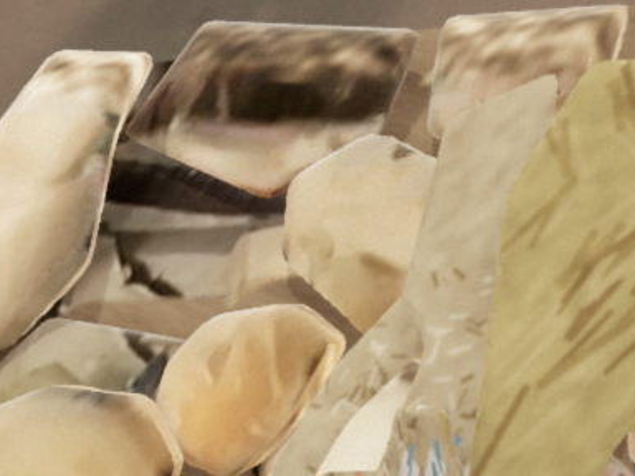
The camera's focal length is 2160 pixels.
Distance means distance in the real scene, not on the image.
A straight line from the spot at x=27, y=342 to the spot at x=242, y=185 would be 0.6ft long.
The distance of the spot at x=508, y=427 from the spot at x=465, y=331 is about 0.2ft.
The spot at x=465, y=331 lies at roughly 2.1ft from the camera.
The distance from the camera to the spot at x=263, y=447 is 4.2ft.
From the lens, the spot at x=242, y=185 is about 4.9ft away.
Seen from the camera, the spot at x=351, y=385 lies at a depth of 2.2ft.
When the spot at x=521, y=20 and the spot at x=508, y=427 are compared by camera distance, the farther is the spot at x=521, y=20.
